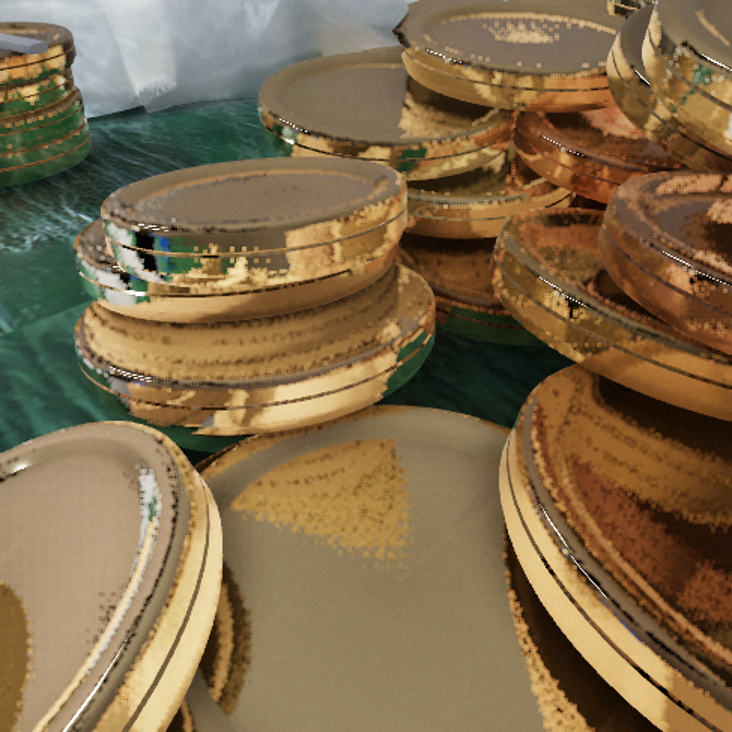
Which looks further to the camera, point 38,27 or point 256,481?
point 38,27

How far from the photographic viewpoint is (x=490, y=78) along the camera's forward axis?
183mm

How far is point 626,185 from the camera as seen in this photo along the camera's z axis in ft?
0.437

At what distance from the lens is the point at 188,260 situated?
116mm

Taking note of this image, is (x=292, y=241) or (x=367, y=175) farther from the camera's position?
(x=367, y=175)

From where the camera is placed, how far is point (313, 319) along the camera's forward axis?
5.31 inches

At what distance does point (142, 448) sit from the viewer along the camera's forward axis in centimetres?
10.0

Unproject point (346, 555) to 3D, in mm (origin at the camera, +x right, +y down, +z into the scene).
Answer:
(-3, 27, 102)

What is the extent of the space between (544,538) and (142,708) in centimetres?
4.8

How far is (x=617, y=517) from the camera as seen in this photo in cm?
9.1

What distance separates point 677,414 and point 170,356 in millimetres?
85

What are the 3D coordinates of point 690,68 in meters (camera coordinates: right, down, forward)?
(0.044, -0.041, 0.098)

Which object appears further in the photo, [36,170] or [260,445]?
[36,170]

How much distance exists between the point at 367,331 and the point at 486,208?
0.204 feet

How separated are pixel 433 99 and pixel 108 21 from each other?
22.2 cm

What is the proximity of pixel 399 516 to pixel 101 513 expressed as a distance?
43 millimetres

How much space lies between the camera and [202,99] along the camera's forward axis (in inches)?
14.17

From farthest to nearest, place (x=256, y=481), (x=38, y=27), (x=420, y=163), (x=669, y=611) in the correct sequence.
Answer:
(x=38, y=27), (x=420, y=163), (x=256, y=481), (x=669, y=611)

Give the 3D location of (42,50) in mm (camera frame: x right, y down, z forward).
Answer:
(-115, -113, 244)

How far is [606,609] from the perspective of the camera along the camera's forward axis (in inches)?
3.06

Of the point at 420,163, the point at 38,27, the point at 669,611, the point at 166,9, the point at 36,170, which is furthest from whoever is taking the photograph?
the point at 166,9

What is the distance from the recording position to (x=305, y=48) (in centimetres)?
36.8

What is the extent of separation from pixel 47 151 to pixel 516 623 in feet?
0.842
